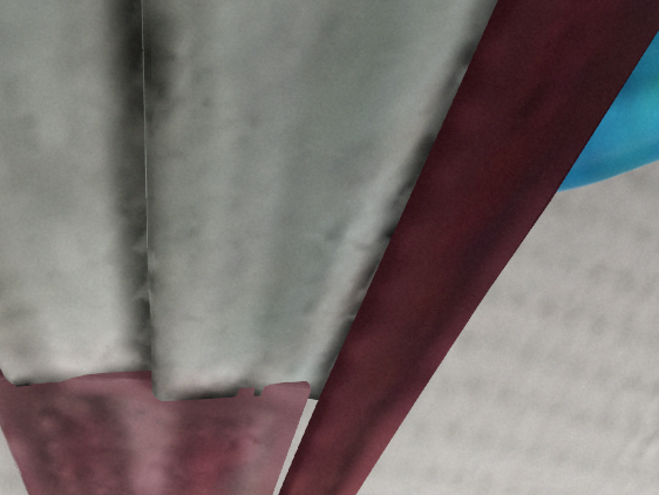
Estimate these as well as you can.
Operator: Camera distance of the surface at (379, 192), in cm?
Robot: 15.8cm.
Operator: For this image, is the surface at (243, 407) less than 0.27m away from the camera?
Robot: Yes.
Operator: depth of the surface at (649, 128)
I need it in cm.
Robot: 17.8cm.
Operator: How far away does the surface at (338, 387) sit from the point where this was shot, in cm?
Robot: 17.7cm.
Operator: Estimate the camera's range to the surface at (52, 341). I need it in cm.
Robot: 16.7cm.
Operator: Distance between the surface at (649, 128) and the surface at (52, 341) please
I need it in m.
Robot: 0.100m.
